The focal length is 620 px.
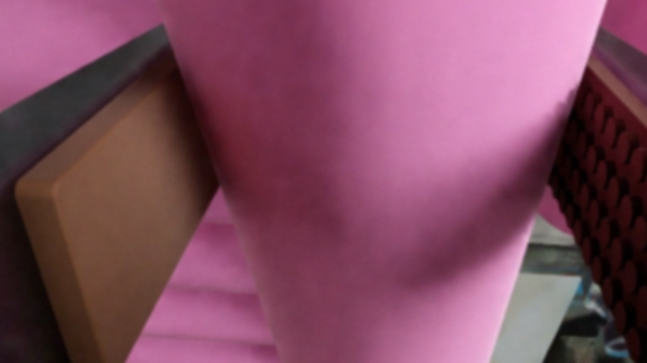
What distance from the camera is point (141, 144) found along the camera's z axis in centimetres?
6.4

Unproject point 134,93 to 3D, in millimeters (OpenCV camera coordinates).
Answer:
(-19, -9, 66)

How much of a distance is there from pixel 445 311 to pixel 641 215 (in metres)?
0.042

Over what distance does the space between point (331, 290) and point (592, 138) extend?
4.0 cm

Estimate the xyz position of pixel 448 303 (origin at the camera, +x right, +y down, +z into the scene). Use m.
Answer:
(0.019, 0.018, 0.089)

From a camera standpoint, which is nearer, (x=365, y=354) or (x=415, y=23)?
(x=415, y=23)

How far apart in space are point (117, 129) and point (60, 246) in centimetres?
1.3

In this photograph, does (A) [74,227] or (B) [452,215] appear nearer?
(A) [74,227]

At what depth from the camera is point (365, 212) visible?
0.070 meters

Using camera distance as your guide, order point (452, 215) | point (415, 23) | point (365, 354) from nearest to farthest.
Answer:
point (415, 23) → point (452, 215) → point (365, 354)

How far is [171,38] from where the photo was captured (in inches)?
2.73

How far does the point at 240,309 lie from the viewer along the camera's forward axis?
299mm

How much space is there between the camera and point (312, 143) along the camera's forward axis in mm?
63

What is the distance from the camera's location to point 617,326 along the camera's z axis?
0.186 ft

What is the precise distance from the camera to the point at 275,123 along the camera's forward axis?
64 millimetres

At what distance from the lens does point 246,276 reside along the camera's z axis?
0.856 ft

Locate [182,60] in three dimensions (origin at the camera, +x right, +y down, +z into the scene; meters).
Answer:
(-0.015, -0.013, 0.070)

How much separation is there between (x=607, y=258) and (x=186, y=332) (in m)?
0.275

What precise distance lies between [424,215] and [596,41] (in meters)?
0.034

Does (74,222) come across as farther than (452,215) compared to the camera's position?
No

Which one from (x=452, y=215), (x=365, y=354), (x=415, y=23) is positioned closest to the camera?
(x=415, y=23)

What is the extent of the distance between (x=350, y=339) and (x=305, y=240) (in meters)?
0.027

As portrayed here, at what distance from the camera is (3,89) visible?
0.192m
